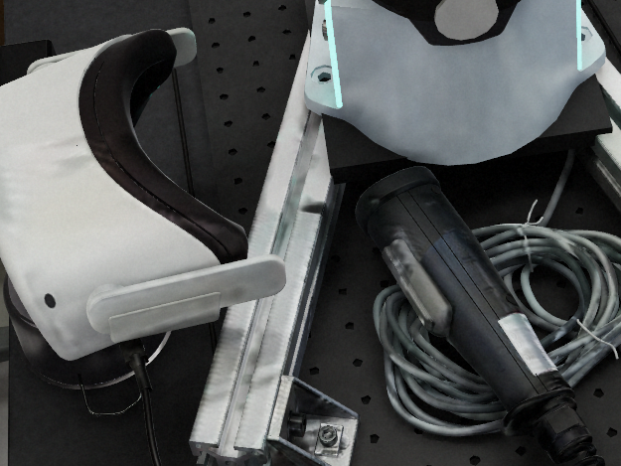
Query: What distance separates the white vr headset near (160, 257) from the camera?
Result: 668 millimetres.
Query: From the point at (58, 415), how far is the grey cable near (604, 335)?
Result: 312 millimetres.
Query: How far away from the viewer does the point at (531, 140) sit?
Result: 806 millimetres.
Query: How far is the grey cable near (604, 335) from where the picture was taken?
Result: 746 millimetres.
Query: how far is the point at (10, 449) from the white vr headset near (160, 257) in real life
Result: 186 millimetres.
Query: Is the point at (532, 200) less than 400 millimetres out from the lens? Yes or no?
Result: No.
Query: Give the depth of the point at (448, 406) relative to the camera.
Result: 729 millimetres.
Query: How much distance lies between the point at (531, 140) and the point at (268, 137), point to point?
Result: 179 millimetres.
